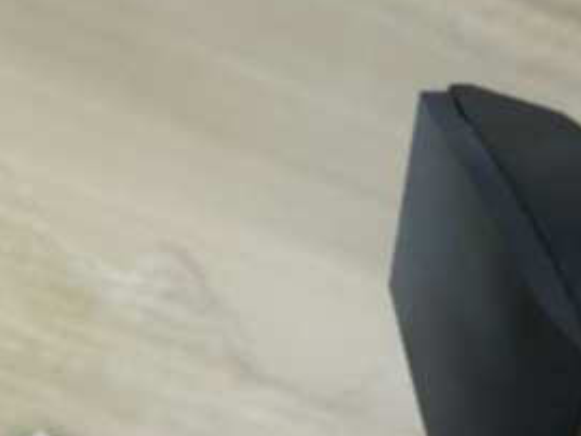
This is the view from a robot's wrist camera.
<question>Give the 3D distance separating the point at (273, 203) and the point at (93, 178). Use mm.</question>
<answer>Close to 30 mm.</answer>
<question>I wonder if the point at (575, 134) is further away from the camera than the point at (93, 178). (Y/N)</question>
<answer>N</answer>
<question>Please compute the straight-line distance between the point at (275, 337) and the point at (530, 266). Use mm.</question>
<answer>I get 125 mm.</answer>
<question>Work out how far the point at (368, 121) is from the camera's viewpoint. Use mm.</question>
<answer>It's about 171 mm away.</answer>
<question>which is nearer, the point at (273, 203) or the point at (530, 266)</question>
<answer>The point at (530, 266) is closest.</answer>
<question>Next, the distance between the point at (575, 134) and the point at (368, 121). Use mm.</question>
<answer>Just about 87 mm.</answer>
